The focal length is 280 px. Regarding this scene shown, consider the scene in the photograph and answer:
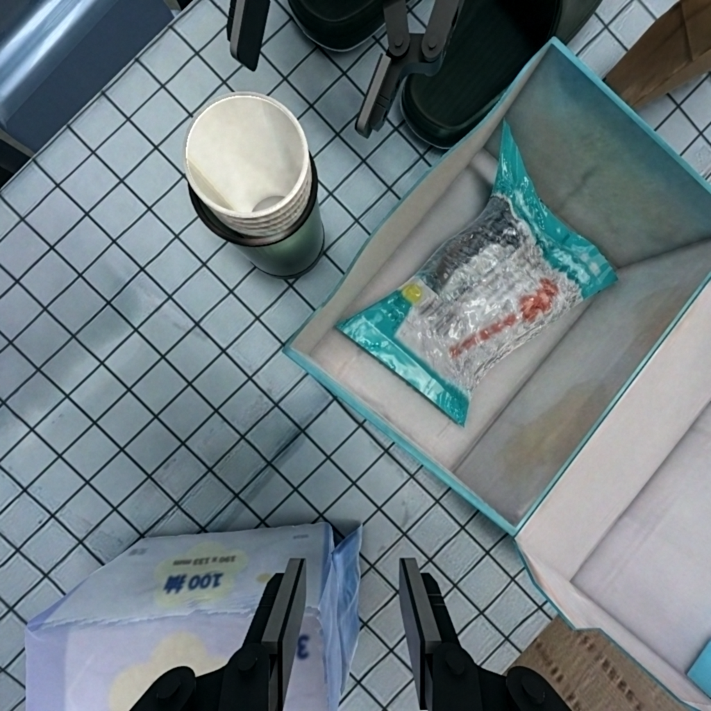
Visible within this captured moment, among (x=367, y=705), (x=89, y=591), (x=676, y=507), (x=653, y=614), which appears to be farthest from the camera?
(x=367, y=705)

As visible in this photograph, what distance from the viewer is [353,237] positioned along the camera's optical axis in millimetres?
280

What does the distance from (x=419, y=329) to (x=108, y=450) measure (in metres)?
0.33

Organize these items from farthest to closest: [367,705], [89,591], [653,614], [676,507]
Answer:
[367,705] → [676,507] → [653,614] → [89,591]

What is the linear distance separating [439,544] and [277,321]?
283 millimetres

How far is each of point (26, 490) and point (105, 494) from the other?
0.253 ft

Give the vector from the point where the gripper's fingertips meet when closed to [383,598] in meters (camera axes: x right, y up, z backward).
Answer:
(0.030, -0.150, -0.165)

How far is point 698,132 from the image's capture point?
0.950ft

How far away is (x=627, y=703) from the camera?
1.038 ft

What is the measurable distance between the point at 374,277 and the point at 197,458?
0.840ft

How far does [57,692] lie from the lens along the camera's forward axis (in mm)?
178

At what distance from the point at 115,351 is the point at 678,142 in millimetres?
619

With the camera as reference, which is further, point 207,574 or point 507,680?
point 207,574

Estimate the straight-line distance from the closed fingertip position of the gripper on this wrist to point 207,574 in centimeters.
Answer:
17.3

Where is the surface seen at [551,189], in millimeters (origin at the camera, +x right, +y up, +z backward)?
(189, 160, -266)

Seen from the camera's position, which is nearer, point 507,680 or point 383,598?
point 507,680

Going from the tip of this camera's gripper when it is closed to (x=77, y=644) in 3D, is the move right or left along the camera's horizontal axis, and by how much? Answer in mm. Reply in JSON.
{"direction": "left", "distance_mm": 182}

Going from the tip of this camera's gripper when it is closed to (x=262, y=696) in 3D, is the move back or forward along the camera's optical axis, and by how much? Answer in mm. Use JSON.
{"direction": "back", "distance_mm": 47}

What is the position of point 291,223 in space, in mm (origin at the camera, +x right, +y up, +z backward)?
(-43, 89, -185)

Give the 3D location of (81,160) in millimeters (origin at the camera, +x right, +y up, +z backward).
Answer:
(-270, 192, -272)

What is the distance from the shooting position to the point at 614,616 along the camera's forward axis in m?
0.25

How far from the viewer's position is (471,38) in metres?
0.27

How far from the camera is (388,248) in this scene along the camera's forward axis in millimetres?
234

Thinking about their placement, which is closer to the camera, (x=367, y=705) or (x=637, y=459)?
(x=637, y=459)

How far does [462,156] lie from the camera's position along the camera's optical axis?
0.21m

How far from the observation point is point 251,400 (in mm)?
278

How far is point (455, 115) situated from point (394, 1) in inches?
5.66
